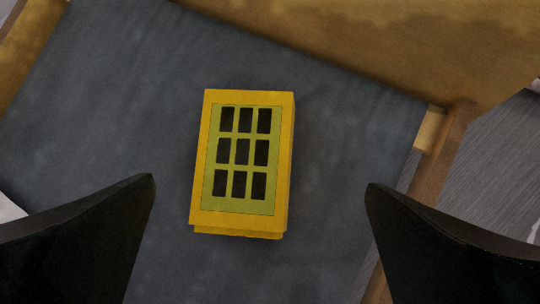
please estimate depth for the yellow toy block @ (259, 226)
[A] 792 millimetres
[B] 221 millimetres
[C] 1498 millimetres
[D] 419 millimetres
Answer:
B
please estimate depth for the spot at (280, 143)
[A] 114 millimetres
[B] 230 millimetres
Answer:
B
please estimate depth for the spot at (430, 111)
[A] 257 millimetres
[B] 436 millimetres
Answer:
A
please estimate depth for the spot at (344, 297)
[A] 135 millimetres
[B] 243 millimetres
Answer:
B
